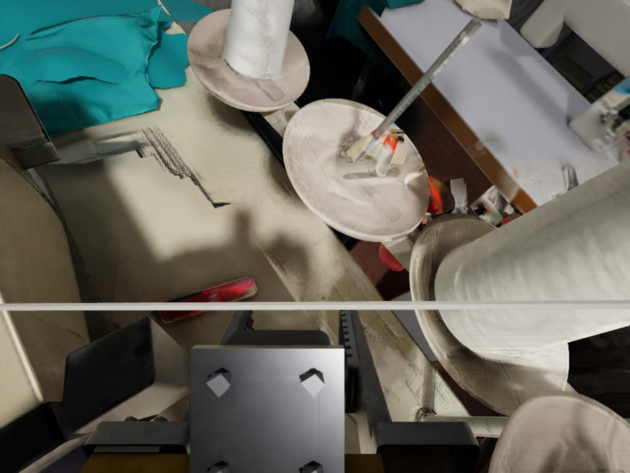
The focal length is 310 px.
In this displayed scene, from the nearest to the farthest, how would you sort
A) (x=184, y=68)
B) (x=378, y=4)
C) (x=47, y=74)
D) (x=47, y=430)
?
(x=47, y=430) → (x=47, y=74) → (x=184, y=68) → (x=378, y=4)

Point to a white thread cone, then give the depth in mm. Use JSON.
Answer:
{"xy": [261, 29], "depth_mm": 225}

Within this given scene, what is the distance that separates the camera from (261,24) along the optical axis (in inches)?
8.75

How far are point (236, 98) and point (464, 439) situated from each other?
25.9 cm

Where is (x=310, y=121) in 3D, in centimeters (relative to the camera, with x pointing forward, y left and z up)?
(24.4, 0.4, 9.2)

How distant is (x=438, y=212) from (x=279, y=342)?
0.221m

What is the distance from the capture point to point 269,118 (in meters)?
0.266

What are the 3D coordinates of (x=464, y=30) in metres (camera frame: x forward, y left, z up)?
(0.153, -0.075, 0.103)

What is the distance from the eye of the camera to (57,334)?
0.198m

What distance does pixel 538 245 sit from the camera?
0.457 feet

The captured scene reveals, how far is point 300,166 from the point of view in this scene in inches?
8.83

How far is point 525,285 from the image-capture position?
0.143 m

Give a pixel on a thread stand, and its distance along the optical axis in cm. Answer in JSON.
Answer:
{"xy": [357, 188], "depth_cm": 23.1}

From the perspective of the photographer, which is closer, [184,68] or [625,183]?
[625,183]

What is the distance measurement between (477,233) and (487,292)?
0.256 feet

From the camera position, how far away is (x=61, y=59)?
39.1cm

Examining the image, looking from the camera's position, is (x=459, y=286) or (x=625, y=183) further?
(x=459, y=286)

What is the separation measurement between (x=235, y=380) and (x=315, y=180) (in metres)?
0.183

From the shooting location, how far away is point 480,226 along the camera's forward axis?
22.5 centimetres
